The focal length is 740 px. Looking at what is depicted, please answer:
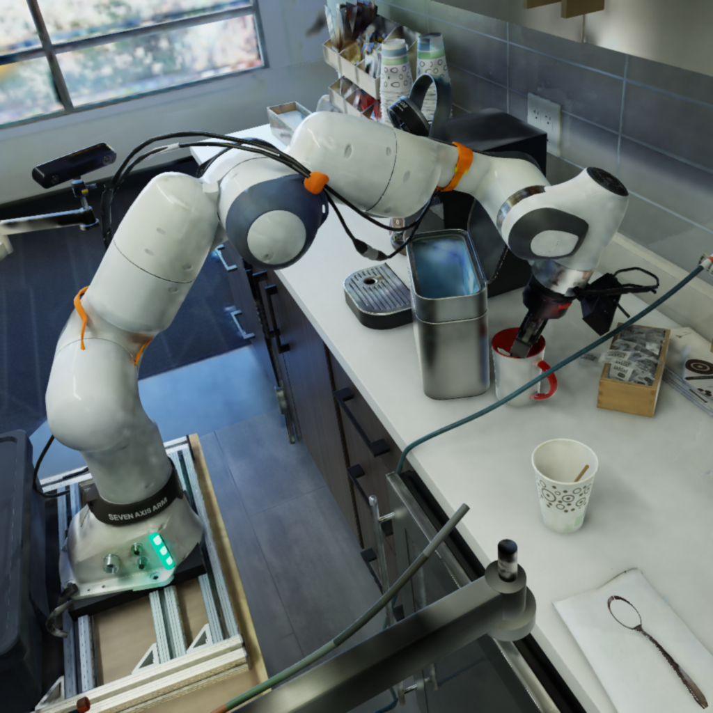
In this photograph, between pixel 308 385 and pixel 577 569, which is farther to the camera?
pixel 308 385

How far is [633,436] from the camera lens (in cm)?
119.5

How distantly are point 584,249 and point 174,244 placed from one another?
57.4 cm

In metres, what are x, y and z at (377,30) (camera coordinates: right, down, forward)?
(0.062, -0.953, 2.166)

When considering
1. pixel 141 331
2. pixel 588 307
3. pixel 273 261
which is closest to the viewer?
pixel 273 261

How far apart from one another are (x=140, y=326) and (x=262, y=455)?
1683 mm

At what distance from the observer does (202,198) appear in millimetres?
866

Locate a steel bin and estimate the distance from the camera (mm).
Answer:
(443, 322), 1230 mm

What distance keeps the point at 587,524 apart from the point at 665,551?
10.7cm

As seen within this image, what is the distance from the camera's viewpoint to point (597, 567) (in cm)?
100.4

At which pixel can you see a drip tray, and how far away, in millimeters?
(380, 290), 1581 millimeters

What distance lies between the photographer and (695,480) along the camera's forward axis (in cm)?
110.6

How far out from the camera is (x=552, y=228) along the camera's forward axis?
998 mm

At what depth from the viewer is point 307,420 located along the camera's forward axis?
2216 millimetres

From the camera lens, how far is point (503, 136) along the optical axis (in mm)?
1431

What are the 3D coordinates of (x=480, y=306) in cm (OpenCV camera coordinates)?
(20.5, -8.3, 122.1)

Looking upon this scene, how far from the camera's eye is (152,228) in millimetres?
855

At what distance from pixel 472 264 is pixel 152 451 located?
62.4 centimetres

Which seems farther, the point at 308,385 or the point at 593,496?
the point at 308,385

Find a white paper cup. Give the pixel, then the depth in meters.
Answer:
[556,493], 1.000 meters
